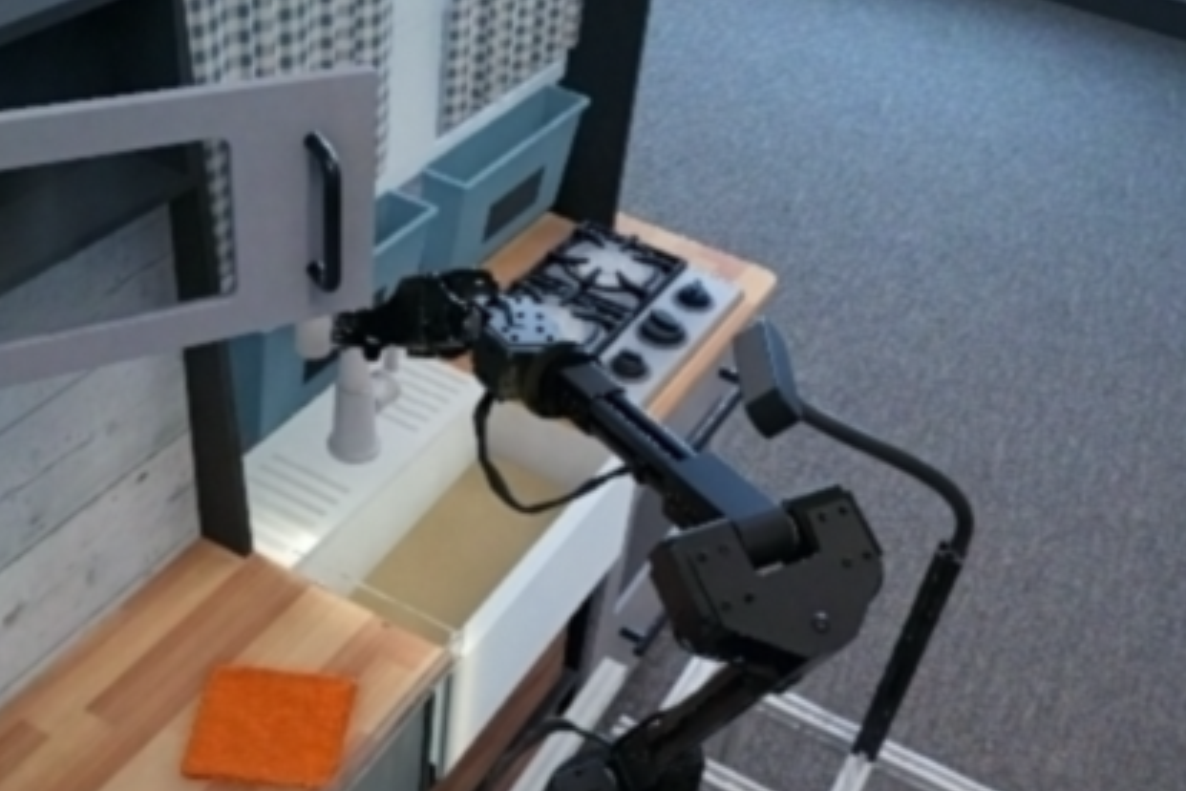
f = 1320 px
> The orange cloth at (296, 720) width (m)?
To fit around the orange cloth at (296, 720), the fingers should spread 0.111 m.
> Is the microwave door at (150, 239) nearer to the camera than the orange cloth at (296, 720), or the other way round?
The nearer to the camera, of the orange cloth at (296, 720) and the microwave door at (150, 239), is the microwave door.
